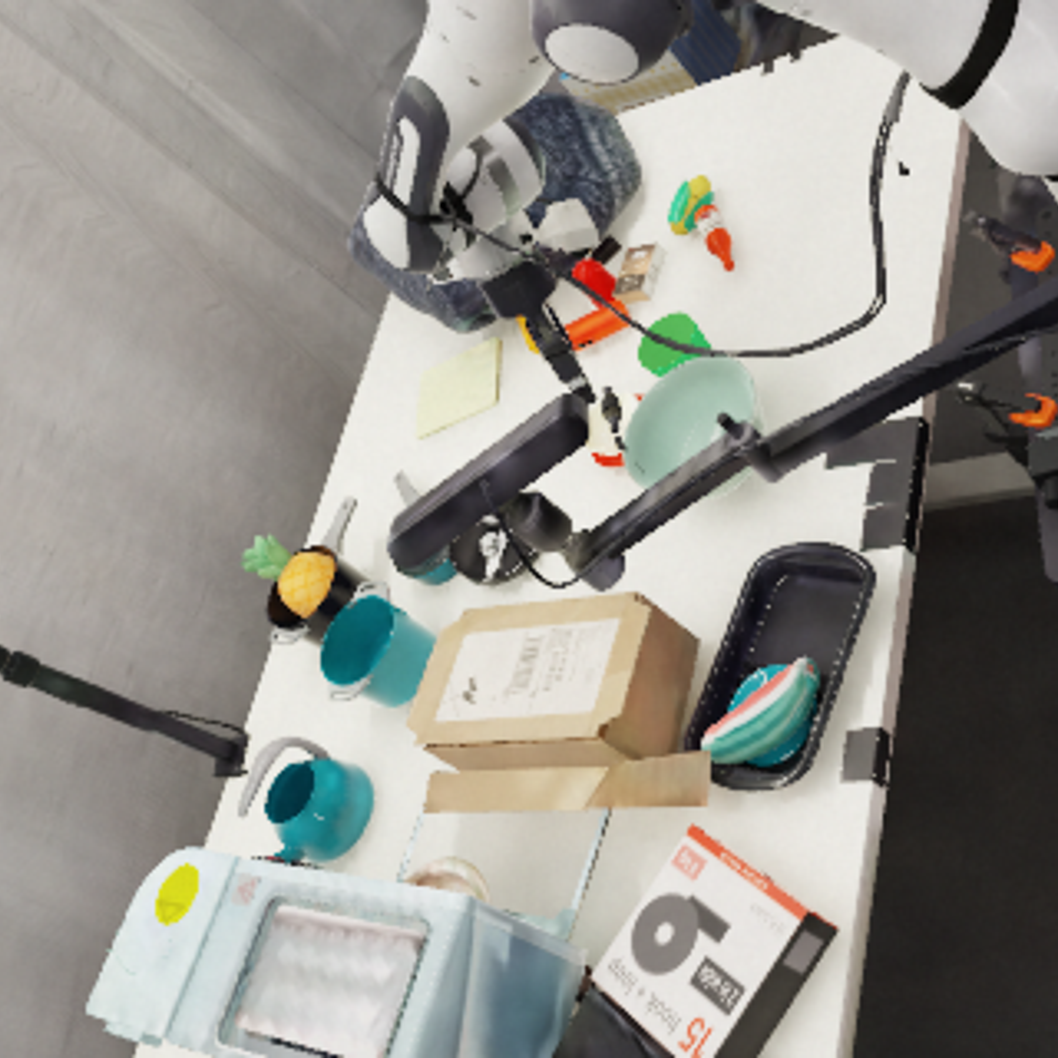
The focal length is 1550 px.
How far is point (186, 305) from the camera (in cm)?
225.1
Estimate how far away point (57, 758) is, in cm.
199.7
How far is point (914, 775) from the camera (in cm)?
229.0
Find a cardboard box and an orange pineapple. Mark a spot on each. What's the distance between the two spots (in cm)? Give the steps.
Cardboard box: pixel (533, 679), depth ≈ 152.2 cm
Orange pineapple: pixel (302, 573), depth ≈ 186.8 cm
Offset across the image ≈ 33.6 cm
Depth offset = 186.8 - 152.2 = 34.6 cm
Distance = √(offset across the image² + depth offset²) = √(33.6² + 34.6²) = 48.2 cm
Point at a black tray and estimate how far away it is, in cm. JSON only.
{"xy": [828, 576], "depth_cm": 153.0}
